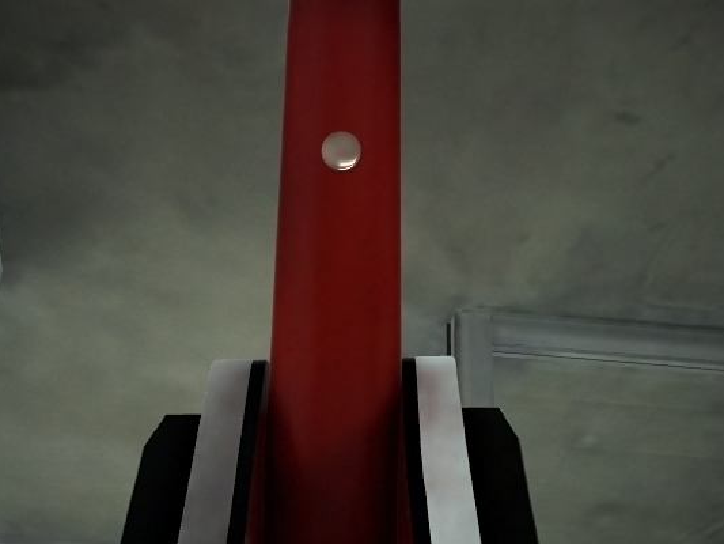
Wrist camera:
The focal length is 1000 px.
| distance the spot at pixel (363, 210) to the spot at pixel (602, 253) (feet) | 6 |
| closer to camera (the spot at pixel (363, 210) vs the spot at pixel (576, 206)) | spot at pixel (363, 210) |
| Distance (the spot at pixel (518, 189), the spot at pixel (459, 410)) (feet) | 5 |
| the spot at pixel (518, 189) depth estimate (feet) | 5 |
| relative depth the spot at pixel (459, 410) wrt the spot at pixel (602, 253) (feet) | -5 |
